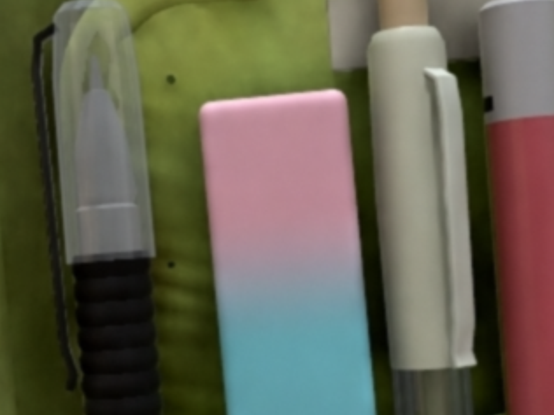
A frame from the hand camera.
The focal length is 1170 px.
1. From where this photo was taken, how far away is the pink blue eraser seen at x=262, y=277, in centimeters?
Estimated at 15.3 cm.
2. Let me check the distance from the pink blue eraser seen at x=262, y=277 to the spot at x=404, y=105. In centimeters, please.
It comes to 2.9 cm.
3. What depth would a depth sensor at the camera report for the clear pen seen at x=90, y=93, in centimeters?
Looks like 15.3 cm.
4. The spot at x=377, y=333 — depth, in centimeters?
Roughly 16.4 cm from the viewpoint.
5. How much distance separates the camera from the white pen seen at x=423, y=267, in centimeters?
Depth: 15.3 cm.
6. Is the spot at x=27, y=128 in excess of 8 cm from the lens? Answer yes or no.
Yes.
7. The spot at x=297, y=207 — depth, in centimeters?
15.3 cm from the camera.
